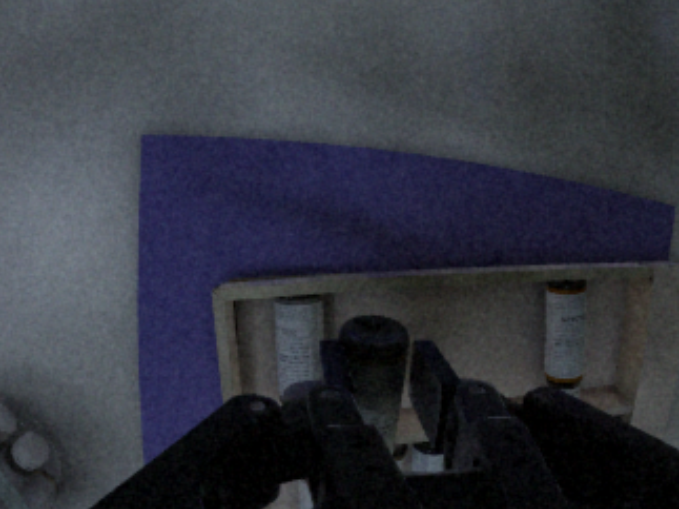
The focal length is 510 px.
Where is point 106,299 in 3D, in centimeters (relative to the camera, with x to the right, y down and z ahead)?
(-12.7, 2.3, 25.4)

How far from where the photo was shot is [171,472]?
0.087 m

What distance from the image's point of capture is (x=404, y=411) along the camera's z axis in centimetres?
27.9

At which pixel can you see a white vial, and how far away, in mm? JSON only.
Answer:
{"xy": [564, 297], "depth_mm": 260}

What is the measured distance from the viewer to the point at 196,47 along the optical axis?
240 mm

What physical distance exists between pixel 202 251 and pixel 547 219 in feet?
0.632

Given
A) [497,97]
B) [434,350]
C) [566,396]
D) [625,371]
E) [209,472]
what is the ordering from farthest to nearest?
[625,371] > [497,97] > [434,350] > [566,396] > [209,472]

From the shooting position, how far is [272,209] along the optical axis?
256mm

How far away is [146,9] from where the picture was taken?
0.233m

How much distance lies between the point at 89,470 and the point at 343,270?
0.201m

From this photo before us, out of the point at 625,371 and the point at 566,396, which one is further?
the point at 625,371

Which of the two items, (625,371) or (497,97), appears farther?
(625,371)

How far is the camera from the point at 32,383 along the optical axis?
0.836 feet

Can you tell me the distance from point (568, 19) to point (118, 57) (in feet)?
0.837

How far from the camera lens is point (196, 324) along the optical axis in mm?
261

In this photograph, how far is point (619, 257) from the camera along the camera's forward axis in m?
0.286

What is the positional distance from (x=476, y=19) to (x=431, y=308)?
0.163 meters

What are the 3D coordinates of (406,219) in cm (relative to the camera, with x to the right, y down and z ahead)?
(3.6, -1.8, 26.6)
